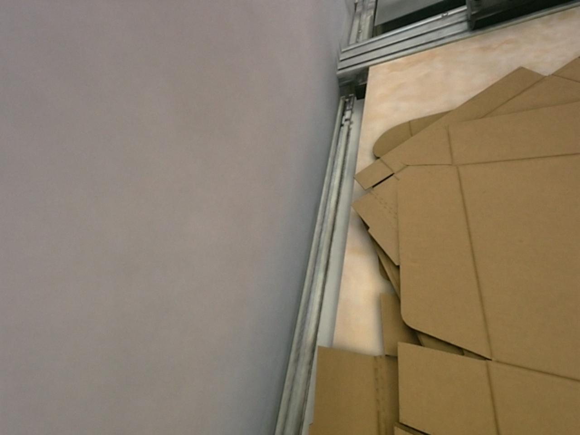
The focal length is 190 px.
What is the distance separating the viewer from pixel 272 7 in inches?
7.79

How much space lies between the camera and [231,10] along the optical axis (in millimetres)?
152

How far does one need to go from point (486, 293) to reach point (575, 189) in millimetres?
120

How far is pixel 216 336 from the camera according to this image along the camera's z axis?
0.155m

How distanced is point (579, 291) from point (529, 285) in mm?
26

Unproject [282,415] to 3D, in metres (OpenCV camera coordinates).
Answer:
(-0.010, 0.250, 0.245)

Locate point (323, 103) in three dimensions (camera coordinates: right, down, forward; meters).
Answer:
(0.061, -0.207, 0.352)

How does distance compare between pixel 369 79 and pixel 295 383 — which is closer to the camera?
pixel 295 383

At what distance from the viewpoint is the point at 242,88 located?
167 millimetres

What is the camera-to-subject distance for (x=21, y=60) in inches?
2.70

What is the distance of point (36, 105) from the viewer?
72mm

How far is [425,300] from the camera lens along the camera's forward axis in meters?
0.175

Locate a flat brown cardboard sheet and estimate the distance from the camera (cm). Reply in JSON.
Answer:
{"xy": [549, 91], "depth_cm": 21.1}

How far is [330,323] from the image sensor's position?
0.272m

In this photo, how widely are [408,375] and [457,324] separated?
0.192 ft

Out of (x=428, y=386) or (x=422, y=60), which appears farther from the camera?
(x=422, y=60)

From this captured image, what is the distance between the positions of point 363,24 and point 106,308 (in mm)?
693

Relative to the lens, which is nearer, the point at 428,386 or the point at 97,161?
the point at 97,161
